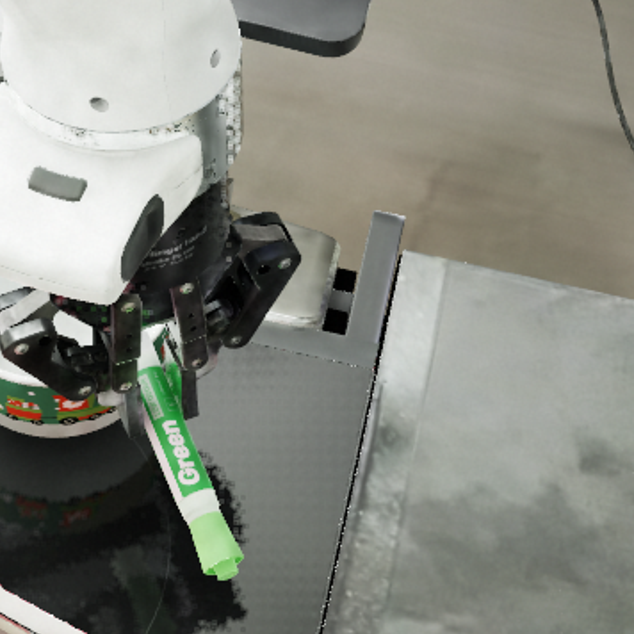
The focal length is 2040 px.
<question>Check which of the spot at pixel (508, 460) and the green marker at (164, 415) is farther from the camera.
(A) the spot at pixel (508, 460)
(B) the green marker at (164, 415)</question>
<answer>(A) the spot at pixel (508, 460)</answer>
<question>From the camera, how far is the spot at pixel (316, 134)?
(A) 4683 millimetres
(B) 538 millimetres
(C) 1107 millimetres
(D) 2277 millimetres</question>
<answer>(D) 2277 millimetres</answer>
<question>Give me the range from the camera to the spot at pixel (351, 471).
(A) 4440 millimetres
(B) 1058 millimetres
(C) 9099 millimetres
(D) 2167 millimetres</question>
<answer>(B) 1058 millimetres</answer>
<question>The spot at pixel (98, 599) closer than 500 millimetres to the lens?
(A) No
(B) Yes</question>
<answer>(A) No</answer>
